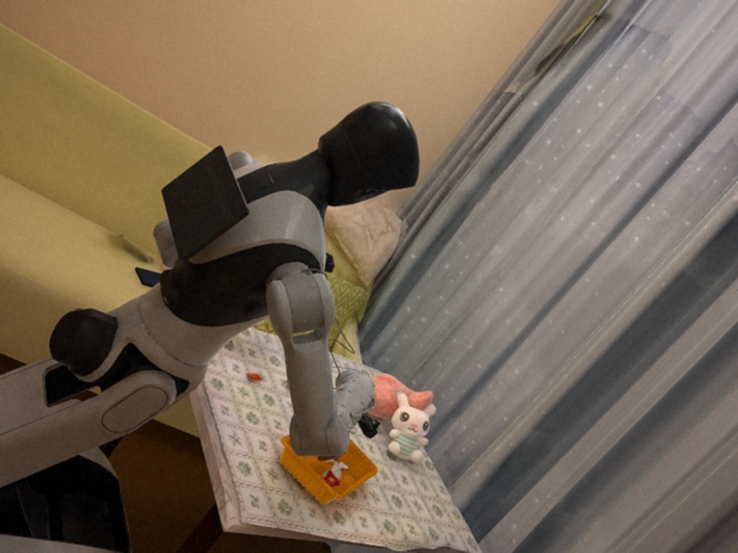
In this picture, how far from the camera is the white plush rabbit at (410, 438)? 7.8 ft
What is the depth value of the point at (345, 300)? 11.0 ft
Find the real distance, not the image one, between the point at (225, 208) and the white plush rabbit at (410, 438). 3.7 ft
